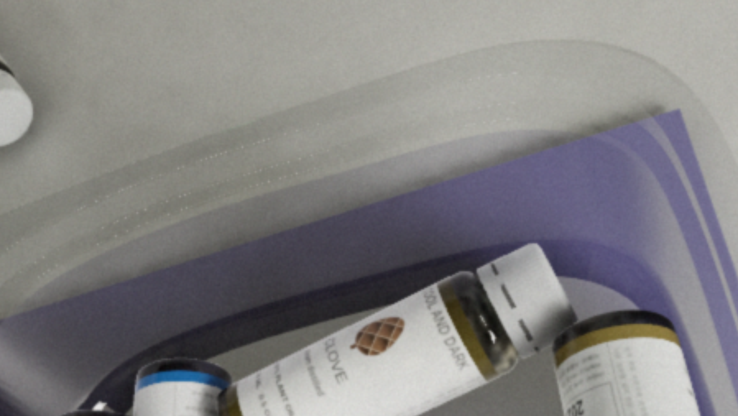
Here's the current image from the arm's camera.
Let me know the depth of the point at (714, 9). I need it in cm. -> Around 28.4 cm.
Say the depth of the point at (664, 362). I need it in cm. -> Around 21.9 cm.
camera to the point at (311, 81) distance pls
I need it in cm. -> Around 32.0 cm.
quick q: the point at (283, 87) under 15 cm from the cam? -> No.
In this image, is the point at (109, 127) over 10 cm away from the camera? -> Yes.
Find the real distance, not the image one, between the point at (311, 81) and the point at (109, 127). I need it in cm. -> Around 6.8 cm.
